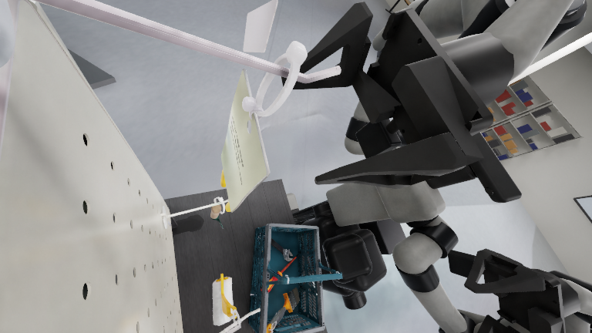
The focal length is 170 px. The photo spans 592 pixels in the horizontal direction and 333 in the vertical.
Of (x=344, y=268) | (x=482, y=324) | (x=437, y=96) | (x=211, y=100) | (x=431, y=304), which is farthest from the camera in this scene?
(x=211, y=100)

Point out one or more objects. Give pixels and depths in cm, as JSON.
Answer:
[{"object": "paint roller", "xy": [227, 308], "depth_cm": 29.5}, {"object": "teal basket", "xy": [274, 302], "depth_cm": 61.4}, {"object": "green trowel", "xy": [216, 208], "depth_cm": 32.6}]

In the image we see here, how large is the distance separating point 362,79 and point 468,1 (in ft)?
0.397

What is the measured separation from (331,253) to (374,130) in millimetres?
553

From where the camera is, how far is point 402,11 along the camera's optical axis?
12.2 centimetres

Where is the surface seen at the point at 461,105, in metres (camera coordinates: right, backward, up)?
(0.096, -0.100, 0.036)

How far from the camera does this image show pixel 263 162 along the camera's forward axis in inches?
3.56

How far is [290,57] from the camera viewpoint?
67 mm

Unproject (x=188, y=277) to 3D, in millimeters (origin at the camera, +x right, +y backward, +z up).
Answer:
(-334, -534, -344)

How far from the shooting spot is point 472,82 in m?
0.114

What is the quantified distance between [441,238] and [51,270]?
62.7cm

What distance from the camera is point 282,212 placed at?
2.515 ft

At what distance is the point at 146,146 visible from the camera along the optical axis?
1.357 metres

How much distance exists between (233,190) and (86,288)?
114 mm

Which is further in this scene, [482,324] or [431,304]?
[431,304]

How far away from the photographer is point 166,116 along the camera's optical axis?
1515 mm

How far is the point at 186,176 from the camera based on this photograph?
55.39 inches

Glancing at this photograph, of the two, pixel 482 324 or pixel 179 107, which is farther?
pixel 179 107
